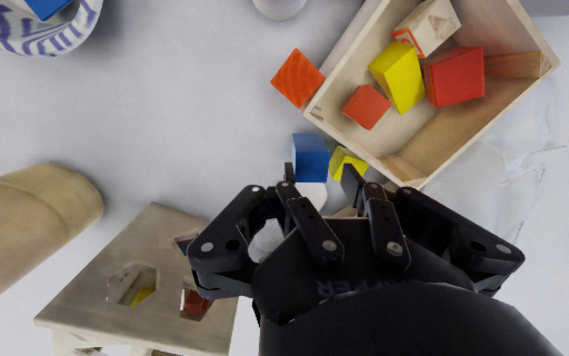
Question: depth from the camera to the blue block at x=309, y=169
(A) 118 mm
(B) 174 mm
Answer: B

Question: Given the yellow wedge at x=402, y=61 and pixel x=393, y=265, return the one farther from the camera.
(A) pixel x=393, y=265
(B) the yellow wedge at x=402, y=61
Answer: B

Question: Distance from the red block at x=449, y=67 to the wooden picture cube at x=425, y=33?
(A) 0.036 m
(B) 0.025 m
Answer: A

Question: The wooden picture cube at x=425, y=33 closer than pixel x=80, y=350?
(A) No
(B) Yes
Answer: B

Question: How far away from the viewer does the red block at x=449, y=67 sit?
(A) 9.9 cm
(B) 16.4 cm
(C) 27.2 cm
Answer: B

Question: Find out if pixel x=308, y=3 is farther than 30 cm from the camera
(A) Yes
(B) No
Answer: B

